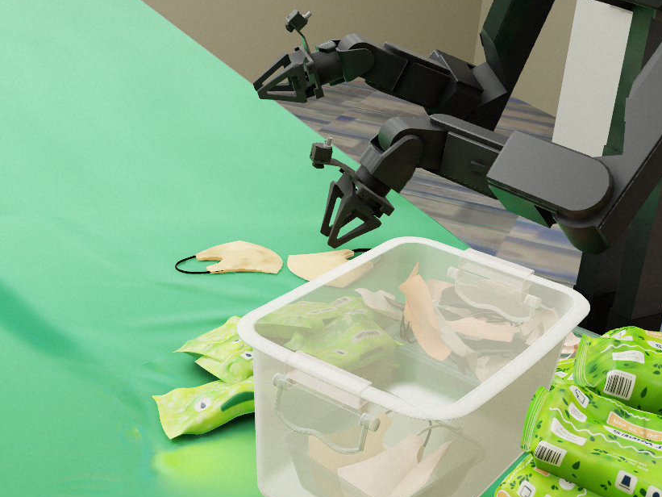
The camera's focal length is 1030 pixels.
Which sits in front relative to the camera, the clear plastic bin at pixel (359, 461) or the small wipes pack at pixel (243, 370)?
clear plastic bin

checking depth order, the tan mask at pixel (241, 256) or the spot at pixel (149, 17) nearer the camera?
tan mask at pixel (241, 256)

What's the range from the camera to the spot at pixel (432, 84)? [meters]
1.81

The spot at pixel (219, 148) is how far from the camera? [meters]
1.93

Please tell me the depth of the spot at pixel (139, 278) as seen from the camera. [meters]
1.41

what is distance of the spot at pixel (285, 156) to the camera
[meters]
1.92

Distance of the spot at pixel (318, 152) from the lens? [meters]
1.44

How far away from the viewer does the spot at pixel (218, 293) sit? [meters]
1.39

